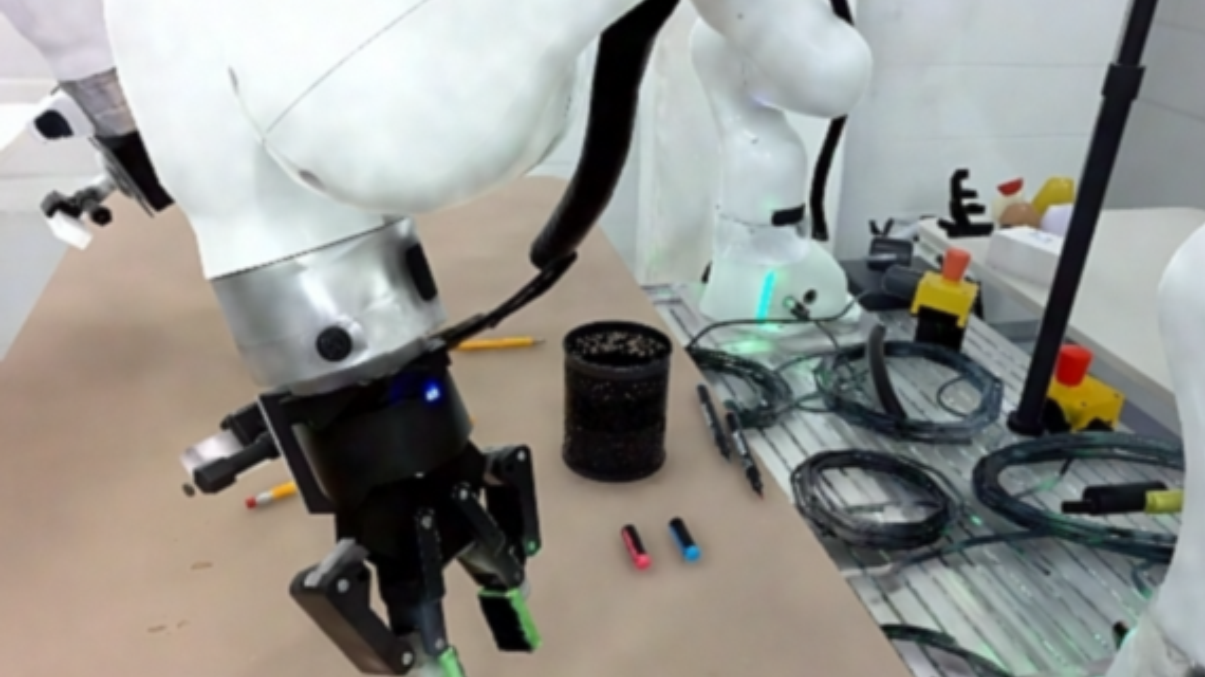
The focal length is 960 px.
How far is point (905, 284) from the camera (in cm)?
133.2
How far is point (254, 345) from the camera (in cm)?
39.0
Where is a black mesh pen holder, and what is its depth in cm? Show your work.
Pixel: (597, 428)
Edge pixels: (617, 319), (617, 482)
Apparent size = 482 - 319 = 163 px
Actual size ≈ 12.8 cm
Depth = focal length * actual size / apparent size = 960 * 12.8 / 163 = 75.4 cm
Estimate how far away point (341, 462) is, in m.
0.408
